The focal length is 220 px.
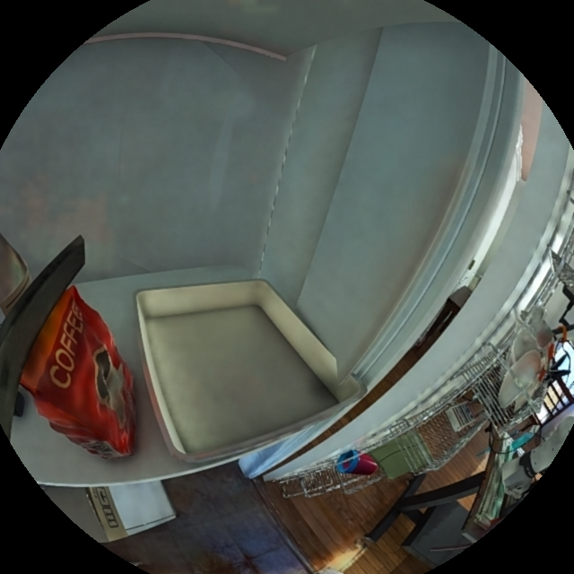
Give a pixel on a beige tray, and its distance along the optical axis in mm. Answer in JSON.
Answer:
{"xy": [220, 338], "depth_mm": 244}

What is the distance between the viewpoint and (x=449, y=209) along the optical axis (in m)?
0.101

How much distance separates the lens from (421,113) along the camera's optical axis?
0.315 ft

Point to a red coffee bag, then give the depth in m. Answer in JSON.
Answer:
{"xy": [73, 340], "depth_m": 0.083}

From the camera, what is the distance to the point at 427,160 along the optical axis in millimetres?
105

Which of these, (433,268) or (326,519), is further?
(326,519)

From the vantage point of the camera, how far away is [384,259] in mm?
150

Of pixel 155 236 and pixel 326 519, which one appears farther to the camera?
pixel 326 519

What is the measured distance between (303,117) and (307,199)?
121mm

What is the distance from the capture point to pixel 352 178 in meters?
0.162

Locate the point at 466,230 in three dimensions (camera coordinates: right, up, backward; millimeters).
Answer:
(119, 37, -107)

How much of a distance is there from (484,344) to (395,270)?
164mm

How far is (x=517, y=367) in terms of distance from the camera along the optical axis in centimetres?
16.2

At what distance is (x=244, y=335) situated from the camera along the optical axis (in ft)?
0.841

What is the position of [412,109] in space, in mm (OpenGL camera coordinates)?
(88, 125, -100)

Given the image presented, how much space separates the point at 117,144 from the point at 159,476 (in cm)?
36.0

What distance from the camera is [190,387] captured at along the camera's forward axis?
18.4 centimetres

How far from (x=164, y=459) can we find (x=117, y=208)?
1.000 feet

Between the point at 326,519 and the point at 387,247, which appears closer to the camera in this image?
the point at 387,247
